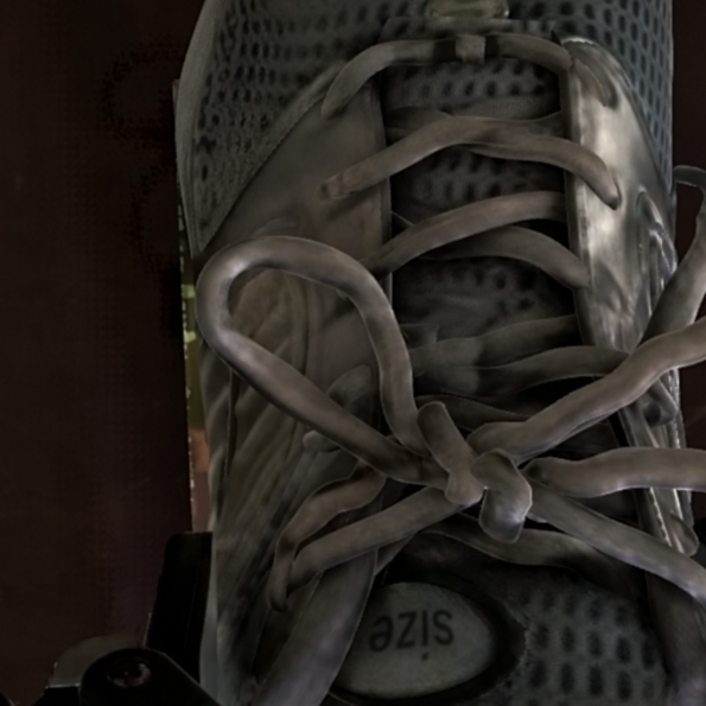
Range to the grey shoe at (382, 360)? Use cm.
12.8 centimetres
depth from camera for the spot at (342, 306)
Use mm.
150 millimetres
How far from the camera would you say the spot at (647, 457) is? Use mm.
125 millimetres
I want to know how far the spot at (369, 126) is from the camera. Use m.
0.155 metres
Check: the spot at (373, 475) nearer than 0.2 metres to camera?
yes
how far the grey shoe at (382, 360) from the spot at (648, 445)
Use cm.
4.1 centimetres
